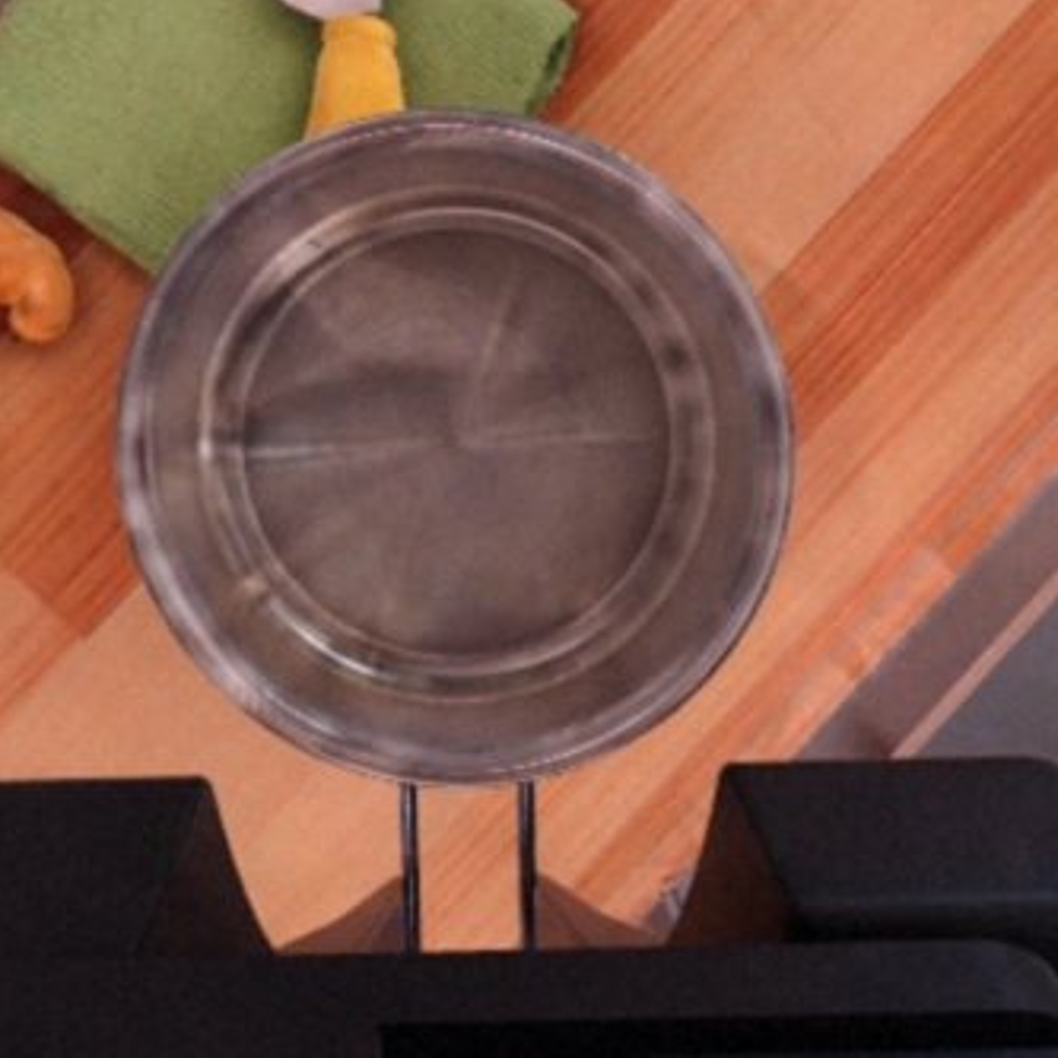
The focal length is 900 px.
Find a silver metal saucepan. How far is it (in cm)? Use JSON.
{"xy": [522, 379], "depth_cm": 15.9}
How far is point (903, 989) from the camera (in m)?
0.04
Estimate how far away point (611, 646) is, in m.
0.15
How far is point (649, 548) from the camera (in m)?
0.16
